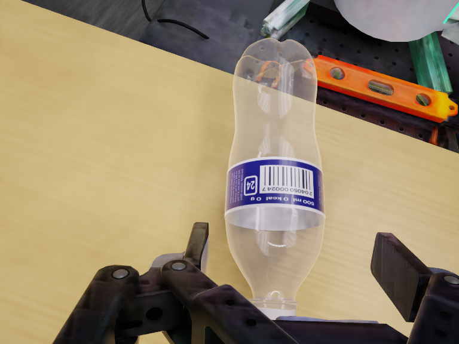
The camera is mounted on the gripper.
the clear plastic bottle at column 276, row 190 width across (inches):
2.4
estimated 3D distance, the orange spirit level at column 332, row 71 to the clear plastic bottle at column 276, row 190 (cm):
27.8
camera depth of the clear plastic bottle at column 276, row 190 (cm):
19.4
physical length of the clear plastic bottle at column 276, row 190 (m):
0.177
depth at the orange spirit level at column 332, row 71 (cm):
41.4
